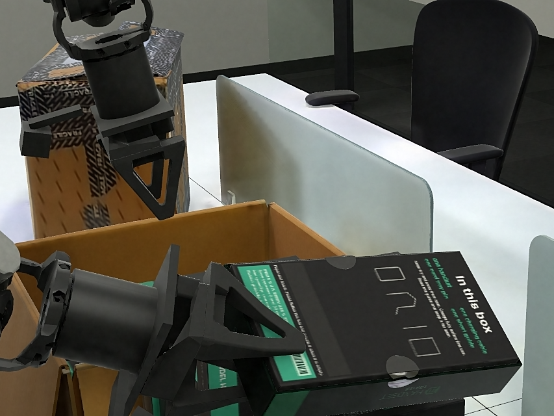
Between point x=91, y=251 and point x=395, y=291, what's the distance?
(1) 1.04 meters (2) 0.54 meters (3) 2.02 meters
=> 1
Between point x=202, y=348 and point x=475, y=331, what's the distance?
(1) 0.38 meters (2) 0.22 meters
=> 2
Between point x=251, y=257 and point x=139, y=168, what's the distance?
(1) 0.28 meters (2) 0.49 meters
=> 1
I'm trying to figure out if point x=202, y=348 or point x=82, y=203 is closer to the camera. Which?
(1) point x=82, y=203 (2) point x=202, y=348
=> 2
How far is point x=251, y=257 from me, looking through this camera?
(1) 9.00 meters (2) 1.89 meters (3) 0.87 meters (4) 4.13 meters
=> 2
